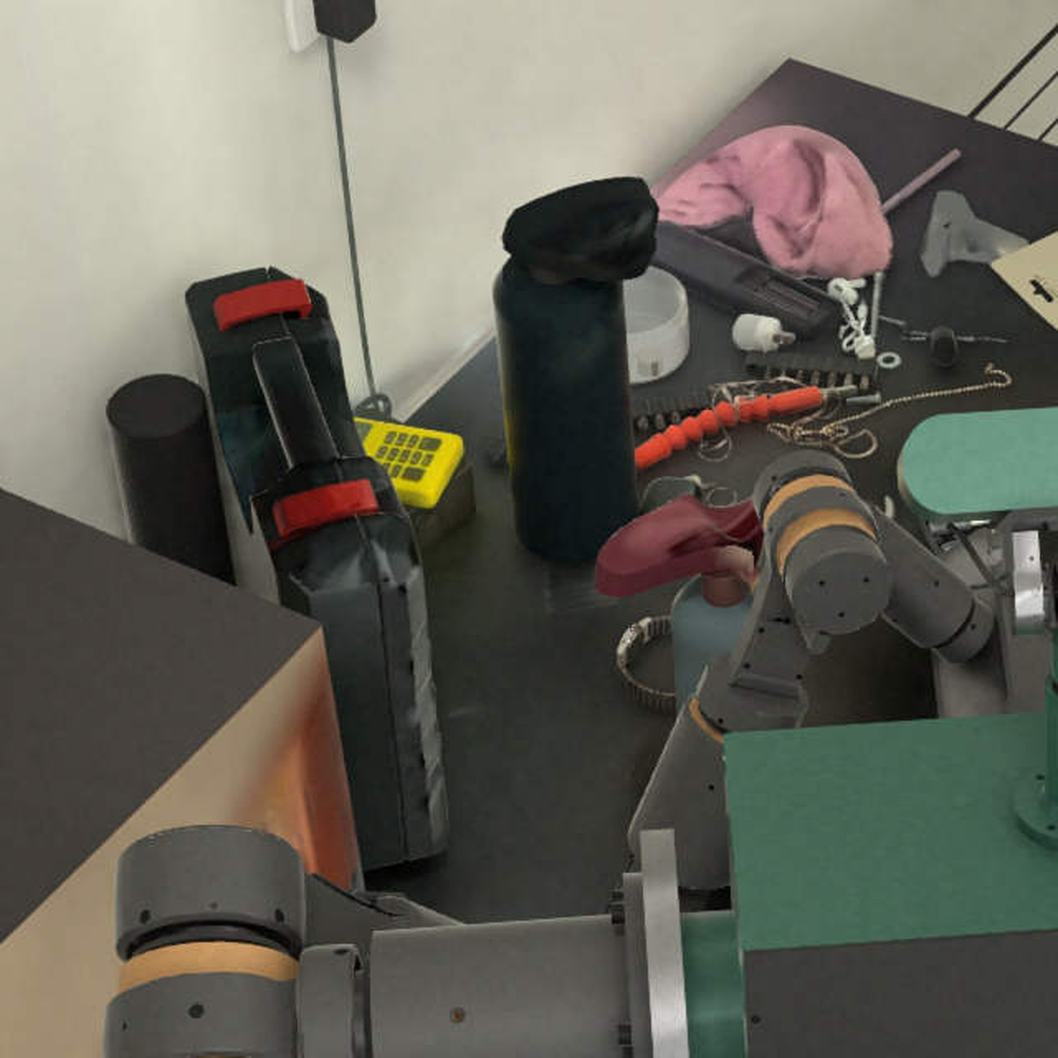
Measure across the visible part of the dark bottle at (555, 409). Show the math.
Real size ≈ 8.1 cm
Opposite edges: (504, 413), (631, 404)
Size in pixels = √((631 - 504)² + (413 - 404)²) = 127 px
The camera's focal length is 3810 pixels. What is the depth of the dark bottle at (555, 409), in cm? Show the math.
Depth = focal length · real size / size in pixels = 3810 · 8.1 / 127 = 243.0 cm
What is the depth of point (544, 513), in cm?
245.3
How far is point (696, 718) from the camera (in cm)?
195.0
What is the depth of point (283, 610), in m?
2.052
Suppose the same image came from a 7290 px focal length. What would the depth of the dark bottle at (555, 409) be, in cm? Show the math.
Depth = focal length · real size / size in pixels = 7290 · 8.1 / 127 = 465.0 cm
